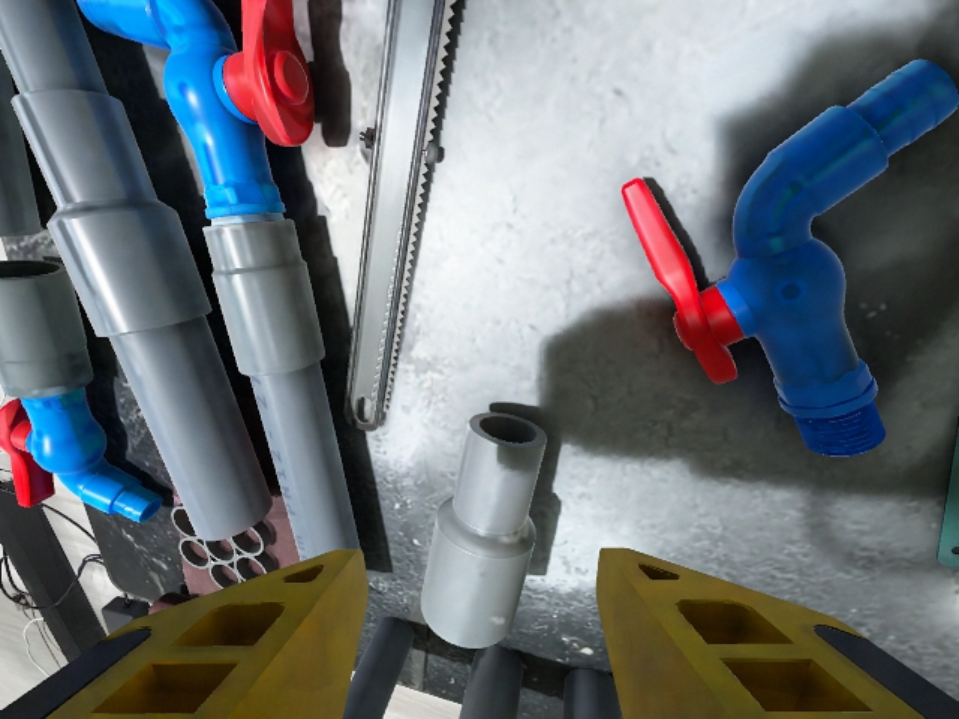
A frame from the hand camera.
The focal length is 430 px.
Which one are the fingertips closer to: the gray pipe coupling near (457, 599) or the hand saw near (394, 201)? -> the gray pipe coupling
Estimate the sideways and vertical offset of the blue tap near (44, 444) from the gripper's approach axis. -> 216mm to the left, then 43mm down
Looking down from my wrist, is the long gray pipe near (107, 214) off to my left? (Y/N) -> Y
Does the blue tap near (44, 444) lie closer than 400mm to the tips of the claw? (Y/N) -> Y
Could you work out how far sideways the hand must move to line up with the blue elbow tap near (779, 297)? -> 81mm to the right
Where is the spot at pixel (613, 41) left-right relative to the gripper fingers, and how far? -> 39mm to the right
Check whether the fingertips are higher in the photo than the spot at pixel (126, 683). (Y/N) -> Y
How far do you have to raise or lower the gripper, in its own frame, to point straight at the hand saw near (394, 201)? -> 70mm up
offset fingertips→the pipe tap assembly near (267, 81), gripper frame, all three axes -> 63mm to the left, then 103mm up, then 79mm forward
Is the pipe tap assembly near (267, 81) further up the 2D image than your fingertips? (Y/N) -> Y
